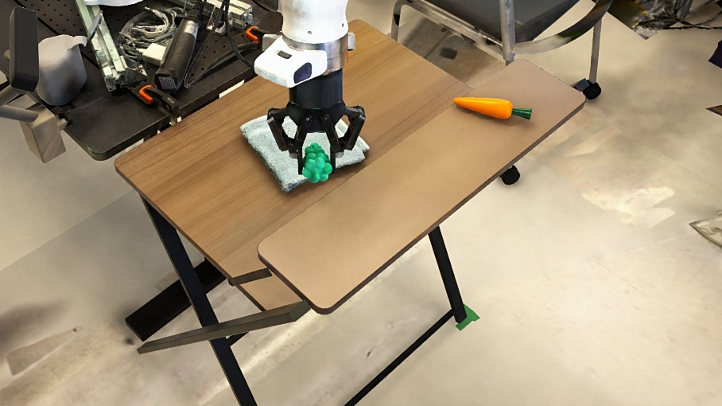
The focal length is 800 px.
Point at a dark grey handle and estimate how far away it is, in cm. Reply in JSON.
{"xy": [170, 65], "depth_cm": 152.7}
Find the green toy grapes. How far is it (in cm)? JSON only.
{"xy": [315, 170], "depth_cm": 116.2}
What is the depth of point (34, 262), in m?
2.140
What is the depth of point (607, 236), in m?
2.216
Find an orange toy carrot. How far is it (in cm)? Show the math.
Location: (491, 105)
Opposite edges: (454, 99), (531, 114)
Size in pixels = √((531 - 454)² + (114 - 99)²) = 78 px
Real size ≈ 12.7 cm
Depth = focal length × real size / size in pixels = 800 × 12.7 / 78 = 130.3 cm
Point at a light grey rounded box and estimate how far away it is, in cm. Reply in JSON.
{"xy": [64, 82], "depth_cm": 149.1}
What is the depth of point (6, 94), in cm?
124.1
